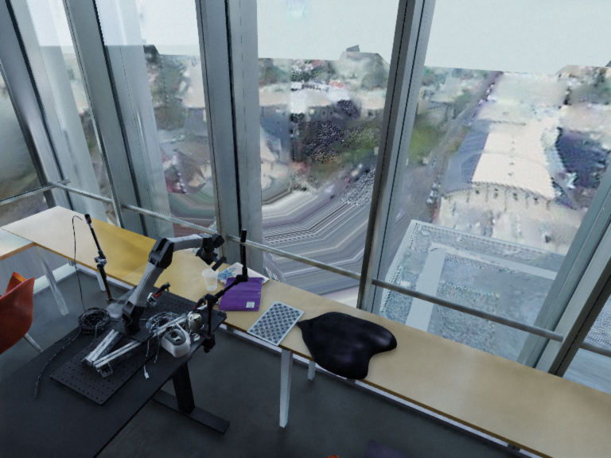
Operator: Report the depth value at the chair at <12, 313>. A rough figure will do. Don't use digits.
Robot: seven feet
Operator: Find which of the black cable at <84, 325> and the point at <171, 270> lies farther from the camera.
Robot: the point at <171, 270>
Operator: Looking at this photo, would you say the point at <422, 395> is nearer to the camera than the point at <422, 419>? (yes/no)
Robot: yes
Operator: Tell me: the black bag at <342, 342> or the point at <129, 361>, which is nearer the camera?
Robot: the point at <129, 361>
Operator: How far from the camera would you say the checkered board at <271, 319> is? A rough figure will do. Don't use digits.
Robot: seven feet
